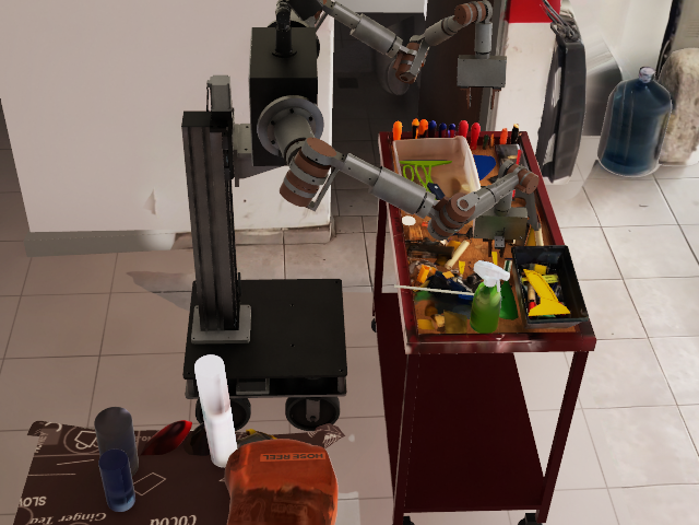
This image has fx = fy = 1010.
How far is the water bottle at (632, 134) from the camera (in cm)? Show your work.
Actual span ≈ 51.4 cm
Edges: (624, 175), (648, 66)
Apparent span = sqrt((648 - 624)^2 + (175 - 66)^2) = 112 px
Distance = focal length * actual span / apparent span = 1010 * 51.4 / 112 = 463.5 cm
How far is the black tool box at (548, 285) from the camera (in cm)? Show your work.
Actual span ≈ 16.6 cm
Edges: (516, 291), (577, 280)
Apparent span = sqrt((577 - 516)^2 + (291 - 280)^2) = 62 px
Distance = focal length * actual span / apparent span = 1010 * 16.6 / 62 = 270.4 cm
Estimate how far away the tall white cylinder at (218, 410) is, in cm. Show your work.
Actual span ≈ 6.2 cm
Edges: (203, 413), (230, 408)
Apparent span = sqrt((230 - 203)^2 + (413 - 408)^2) = 27 px
Distance = focal length * actual span / apparent span = 1010 * 6.2 / 27 = 231.9 cm
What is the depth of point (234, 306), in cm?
324.0
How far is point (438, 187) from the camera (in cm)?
317.1
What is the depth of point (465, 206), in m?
2.451
